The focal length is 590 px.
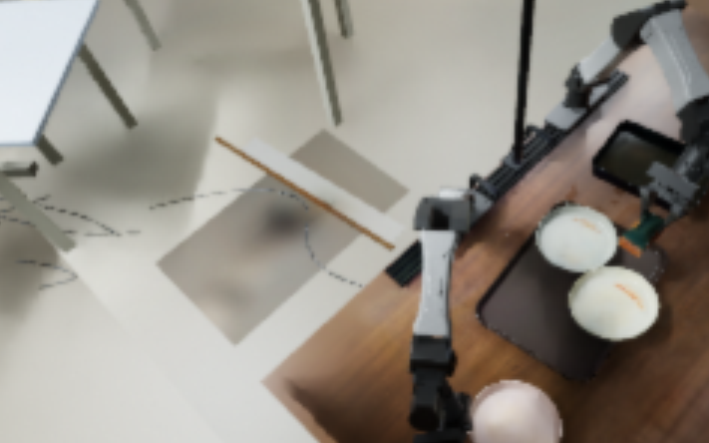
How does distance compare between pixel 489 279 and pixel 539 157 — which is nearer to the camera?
pixel 489 279

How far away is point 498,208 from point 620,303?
0.38 metres

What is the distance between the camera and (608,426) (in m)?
1.12

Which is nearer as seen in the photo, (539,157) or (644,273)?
(644,273)

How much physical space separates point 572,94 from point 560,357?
2.292 feet

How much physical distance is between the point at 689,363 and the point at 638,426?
18.4 centimetres

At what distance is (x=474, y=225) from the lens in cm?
144.2

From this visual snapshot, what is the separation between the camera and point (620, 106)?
160.1 cm

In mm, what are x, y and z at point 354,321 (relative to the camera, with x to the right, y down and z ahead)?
(11, 241, 1356)

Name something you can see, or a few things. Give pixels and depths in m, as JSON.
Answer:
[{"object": "large dark brown tray", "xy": [539, 321], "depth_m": 1.276}, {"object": "white plate", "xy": [525, 426], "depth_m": 1.134}]

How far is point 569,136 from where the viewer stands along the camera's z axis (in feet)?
5.15

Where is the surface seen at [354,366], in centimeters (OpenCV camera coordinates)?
(1.0, 33.1, 129.1)

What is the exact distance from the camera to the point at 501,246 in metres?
1.41

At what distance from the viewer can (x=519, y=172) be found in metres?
1.51

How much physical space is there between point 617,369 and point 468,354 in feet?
1.04

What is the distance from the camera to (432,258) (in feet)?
3.25

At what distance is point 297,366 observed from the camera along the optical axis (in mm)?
1314
